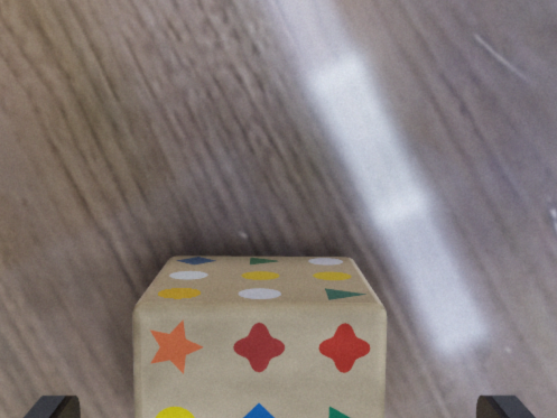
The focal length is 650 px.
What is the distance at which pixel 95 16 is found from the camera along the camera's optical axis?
193mm

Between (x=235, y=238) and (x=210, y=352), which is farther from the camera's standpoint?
(x=235, y=238)

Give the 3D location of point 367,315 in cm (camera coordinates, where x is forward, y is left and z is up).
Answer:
(14.6, -2.0, -2.4)

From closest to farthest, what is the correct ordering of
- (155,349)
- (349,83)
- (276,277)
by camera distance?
(155,349) → (276,277) → (349,83)

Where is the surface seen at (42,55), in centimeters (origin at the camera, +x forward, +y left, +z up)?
(19.4, 7.1, 4.6)

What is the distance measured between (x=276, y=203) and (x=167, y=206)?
0.110 feet

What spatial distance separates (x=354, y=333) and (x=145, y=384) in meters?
0.049

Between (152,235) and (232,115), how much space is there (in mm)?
44

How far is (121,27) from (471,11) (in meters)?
0.104

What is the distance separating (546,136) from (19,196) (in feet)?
0.530

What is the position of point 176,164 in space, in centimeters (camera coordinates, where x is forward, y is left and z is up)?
(19.9, 3.1, 1.4)

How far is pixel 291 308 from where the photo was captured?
0.146 m

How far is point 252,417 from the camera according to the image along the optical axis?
5.84 inches

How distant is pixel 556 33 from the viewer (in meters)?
0.196

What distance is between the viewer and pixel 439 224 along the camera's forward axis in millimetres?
202

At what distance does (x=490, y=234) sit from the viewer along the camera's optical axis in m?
0.203

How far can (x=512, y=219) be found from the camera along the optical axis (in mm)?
203

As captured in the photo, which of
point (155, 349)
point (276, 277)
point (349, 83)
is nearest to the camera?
point (155, 349)

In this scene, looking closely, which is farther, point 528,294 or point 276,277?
point 528,294

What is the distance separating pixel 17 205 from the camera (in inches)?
7.84

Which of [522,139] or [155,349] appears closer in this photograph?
[155,349]

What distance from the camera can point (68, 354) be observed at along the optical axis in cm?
20.5

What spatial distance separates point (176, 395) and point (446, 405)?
0.101 metres
